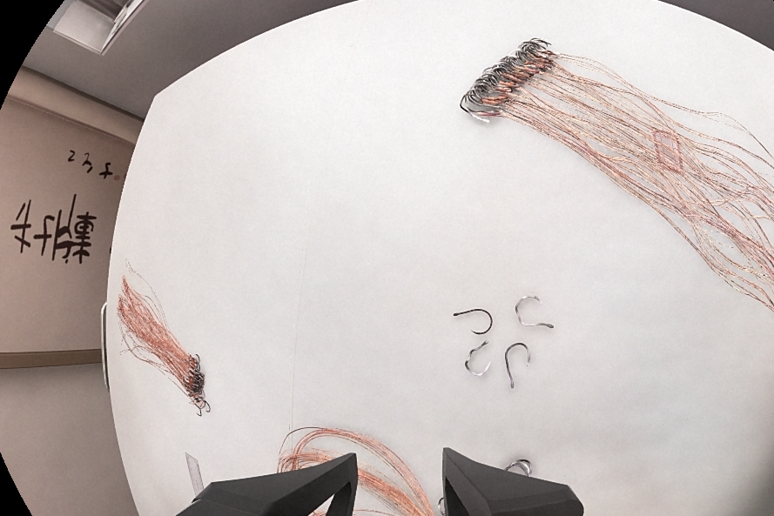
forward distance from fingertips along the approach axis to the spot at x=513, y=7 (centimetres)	11.0
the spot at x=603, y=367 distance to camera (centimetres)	19.4
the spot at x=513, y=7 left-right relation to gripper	right
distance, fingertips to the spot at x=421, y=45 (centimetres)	34.5
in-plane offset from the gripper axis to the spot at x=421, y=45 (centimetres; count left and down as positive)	-1.1, -31.7
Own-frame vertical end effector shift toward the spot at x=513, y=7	up
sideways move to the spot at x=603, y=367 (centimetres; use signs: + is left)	-14.3
